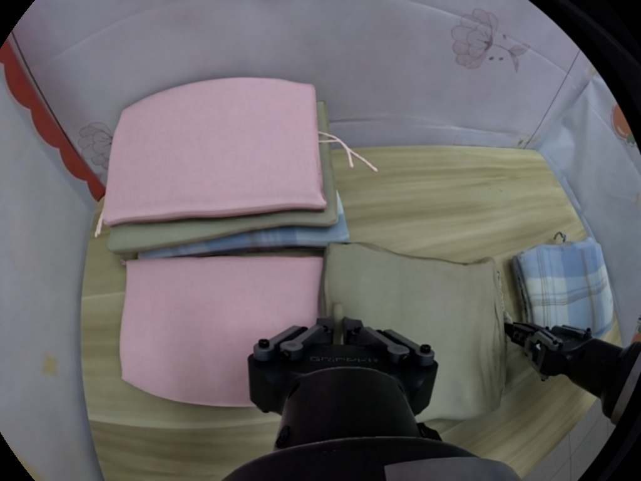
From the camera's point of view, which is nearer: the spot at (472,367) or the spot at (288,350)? spot at (288,350)
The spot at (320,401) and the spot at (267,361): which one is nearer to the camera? spot at (320,401)
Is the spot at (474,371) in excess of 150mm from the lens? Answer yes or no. yes
